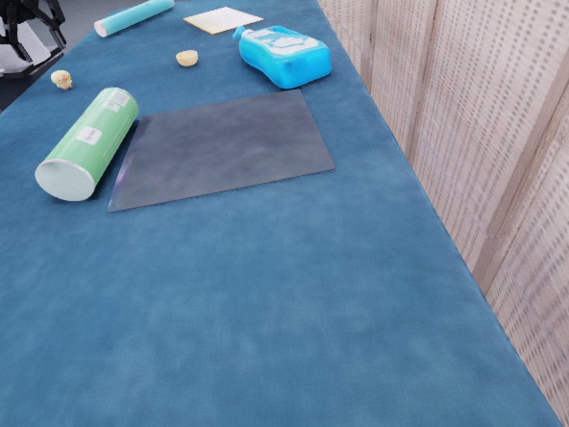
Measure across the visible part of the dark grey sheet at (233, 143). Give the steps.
Physical span ≈ 29.8 cm
Edge pixels: (121, 165), (316, 128)
Apparent span = √((316 − 121)² + (165 − 128)²) = 198 px
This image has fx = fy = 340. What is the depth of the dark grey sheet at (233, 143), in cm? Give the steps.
Depth = focal length × physical span ÷ apparent span = 340 × 29.8 ÷ 198 = 51.2 cm
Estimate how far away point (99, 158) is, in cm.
45.9
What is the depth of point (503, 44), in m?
0.62
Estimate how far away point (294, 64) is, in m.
0.62
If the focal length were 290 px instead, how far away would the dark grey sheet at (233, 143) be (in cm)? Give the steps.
Depth = focal length × physical span ÷ apparent span = 290 × 29.8 ÷ 198 = 43.6 cm
